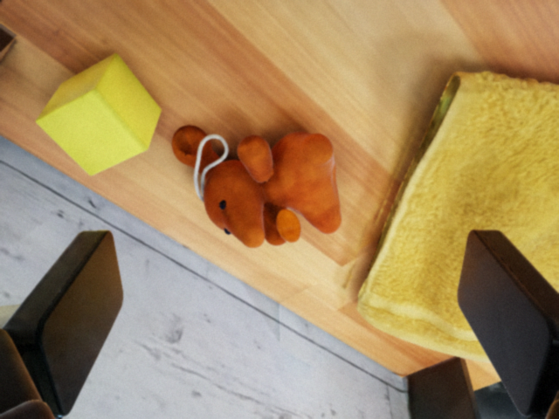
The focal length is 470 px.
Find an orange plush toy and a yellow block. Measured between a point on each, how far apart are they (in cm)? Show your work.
Orange plush toy: at (293, 165), depth ≈ 18.9 cm
Yellow block: at (84, 108), depth ≈ 16.7 cm
Offset in the image plane ≈ 7.7 cm
Depth offset = 18.9 - 16.7 = 2.2 cm
Distance = √(offset in the image plane² + depth offset²) = √(7.7² + 2.2²) = 8.0 cm
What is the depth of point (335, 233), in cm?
25.4
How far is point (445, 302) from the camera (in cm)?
25.2
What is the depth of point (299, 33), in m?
0.178
